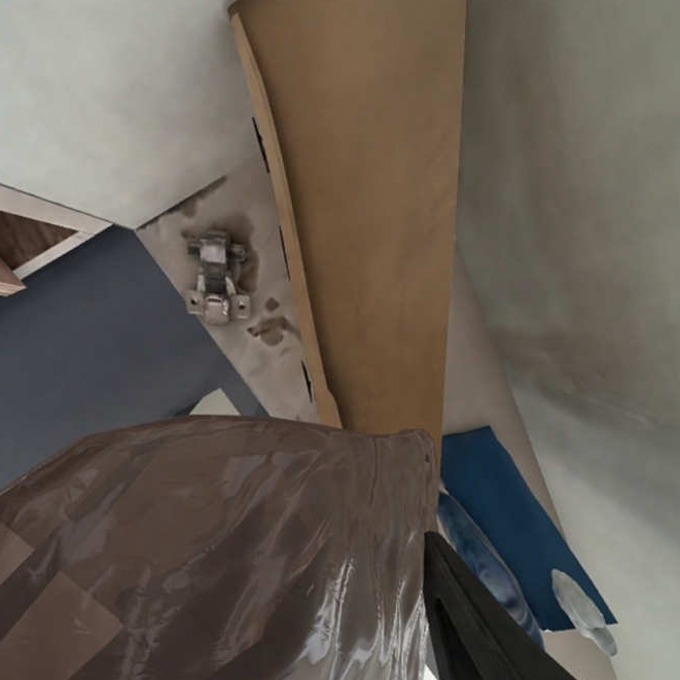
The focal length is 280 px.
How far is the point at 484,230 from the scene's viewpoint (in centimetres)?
26.0

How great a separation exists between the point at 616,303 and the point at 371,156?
0.582 feet

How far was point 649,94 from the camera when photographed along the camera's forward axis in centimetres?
12.9

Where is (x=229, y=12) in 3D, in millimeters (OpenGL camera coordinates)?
(-50, 144, -132)

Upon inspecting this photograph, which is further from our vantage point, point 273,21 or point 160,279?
point 160,279

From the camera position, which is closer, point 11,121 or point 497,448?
point 11,121

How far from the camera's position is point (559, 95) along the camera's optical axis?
0.16 m

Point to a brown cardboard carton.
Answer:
(369,312)

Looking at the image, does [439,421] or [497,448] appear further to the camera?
[497,448]

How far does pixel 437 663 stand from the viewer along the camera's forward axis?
68 millimetres

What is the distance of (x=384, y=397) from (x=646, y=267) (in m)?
0.16

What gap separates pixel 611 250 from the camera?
17.1cm

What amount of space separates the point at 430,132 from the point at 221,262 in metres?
0.19

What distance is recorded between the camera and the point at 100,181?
0.18m

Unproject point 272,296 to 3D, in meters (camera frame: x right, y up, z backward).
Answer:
(-0.071, 0.041, -0.285)

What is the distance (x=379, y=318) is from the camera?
6.37 inches

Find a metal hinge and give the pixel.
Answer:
(228, 307)

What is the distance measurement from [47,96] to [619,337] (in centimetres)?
33.3

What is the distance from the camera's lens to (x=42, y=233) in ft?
0.81
